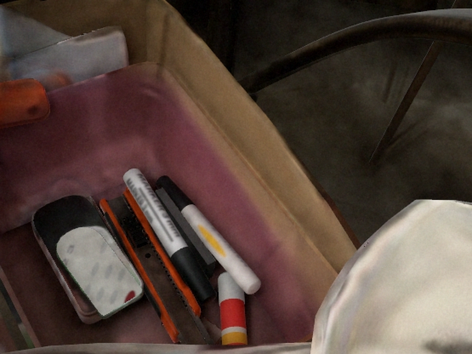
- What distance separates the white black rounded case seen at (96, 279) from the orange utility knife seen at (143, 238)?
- 48 mm
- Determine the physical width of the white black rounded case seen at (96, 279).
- 49 mm
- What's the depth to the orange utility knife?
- 452 mm
